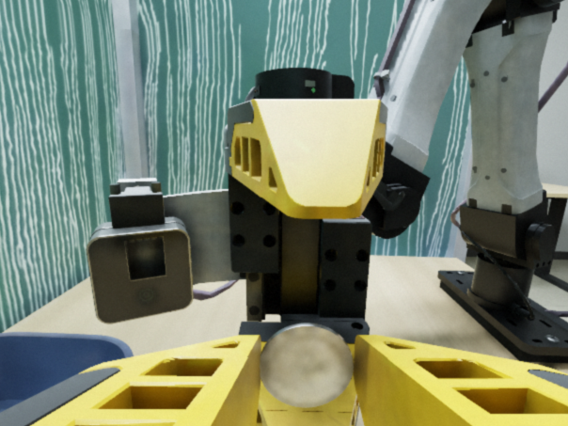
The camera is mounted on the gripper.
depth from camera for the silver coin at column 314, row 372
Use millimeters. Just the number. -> 76
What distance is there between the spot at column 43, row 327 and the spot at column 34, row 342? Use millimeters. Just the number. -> 154
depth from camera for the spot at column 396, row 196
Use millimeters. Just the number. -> 224
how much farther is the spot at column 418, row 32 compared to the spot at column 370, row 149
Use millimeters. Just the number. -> 175
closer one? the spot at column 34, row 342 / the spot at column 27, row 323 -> spot at column 34, row 342
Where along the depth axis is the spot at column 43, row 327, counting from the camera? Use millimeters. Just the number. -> 362
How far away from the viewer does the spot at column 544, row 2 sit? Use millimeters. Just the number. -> 261
